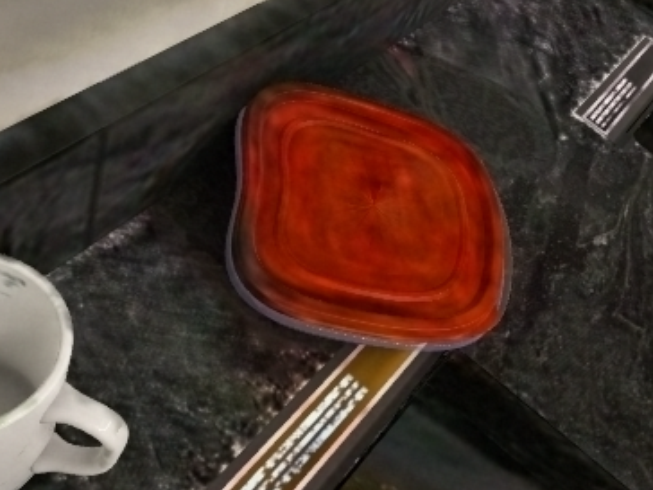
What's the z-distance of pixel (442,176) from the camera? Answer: 51.4 centimeters
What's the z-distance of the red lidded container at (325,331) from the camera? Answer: 42.9 centimeters
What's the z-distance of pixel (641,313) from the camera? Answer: 56.3 centimeters
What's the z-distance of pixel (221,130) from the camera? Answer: 50.2 centimeters
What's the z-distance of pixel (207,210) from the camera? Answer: 50.7 centimeters
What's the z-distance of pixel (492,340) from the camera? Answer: 51.2 centimeters
